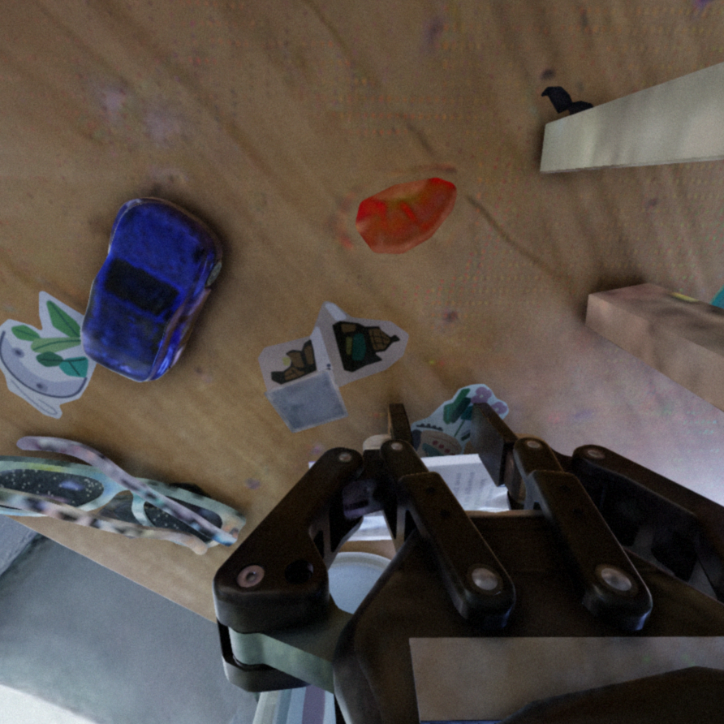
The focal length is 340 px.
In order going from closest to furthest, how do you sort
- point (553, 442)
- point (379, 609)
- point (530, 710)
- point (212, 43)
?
point (530, 710)
point (379, 609)
point (212, 43)
point (553, 442)

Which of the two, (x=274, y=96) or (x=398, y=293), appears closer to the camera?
(x=274, y=96)

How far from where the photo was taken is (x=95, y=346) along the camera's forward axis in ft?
0.428

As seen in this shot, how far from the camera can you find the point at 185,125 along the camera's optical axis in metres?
0.116

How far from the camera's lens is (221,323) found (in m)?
0.149

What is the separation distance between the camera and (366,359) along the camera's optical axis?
0.157 m

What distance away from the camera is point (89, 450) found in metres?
0.175

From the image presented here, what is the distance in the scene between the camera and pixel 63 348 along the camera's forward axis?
0.506 ft

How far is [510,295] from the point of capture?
0.143 m

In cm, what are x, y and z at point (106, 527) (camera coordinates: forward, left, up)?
(16.8, 12.3, -8.0)

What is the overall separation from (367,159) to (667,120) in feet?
0.272

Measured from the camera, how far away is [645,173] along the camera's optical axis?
12.2 centimetres

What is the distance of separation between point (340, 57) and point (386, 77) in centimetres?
1.5

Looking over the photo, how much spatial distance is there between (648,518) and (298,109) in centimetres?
16.8

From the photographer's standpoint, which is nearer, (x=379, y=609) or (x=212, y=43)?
(x=379, y=609)

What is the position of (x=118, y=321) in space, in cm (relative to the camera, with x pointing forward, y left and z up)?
(12.3, 8.6, 1.4)

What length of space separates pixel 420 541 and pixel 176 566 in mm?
218
